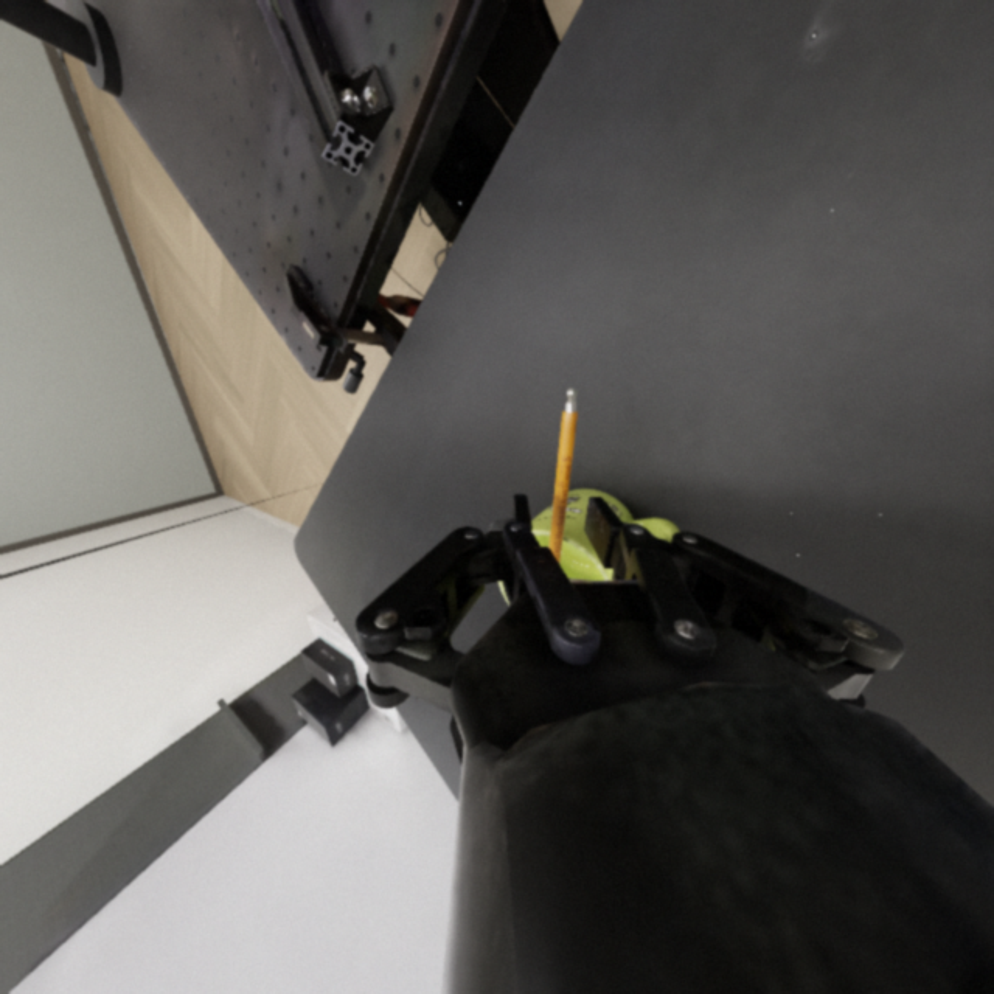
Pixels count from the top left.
In the wrist view, how should the gripper be shifted to sit in line with the point at column 705, row 182? Answer: The move is 86mm right and 173mm up.
In this image, is the point at column 510, row 238 less than 300mm from the tips of the fingers? Reply YES or NO. Answer: YES.
Give the two-axis move, ignoring depth, that centers the gripper on the point at column 490, row 14. Answer: The move is 40mm left and 286mm up.
